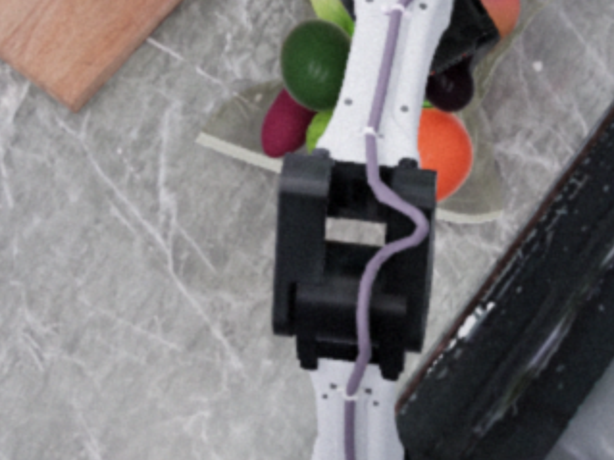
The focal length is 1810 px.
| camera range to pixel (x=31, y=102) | 1.59 m. |
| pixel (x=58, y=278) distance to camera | 1.52 m. |
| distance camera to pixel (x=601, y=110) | 1.55 m. |
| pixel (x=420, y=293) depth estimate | 1.06 m. |
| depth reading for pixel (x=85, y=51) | 1.59 m. |
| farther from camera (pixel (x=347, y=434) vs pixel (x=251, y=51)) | Pixel (x=251, y=51). |
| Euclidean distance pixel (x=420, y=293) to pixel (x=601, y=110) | 0.54 m. |
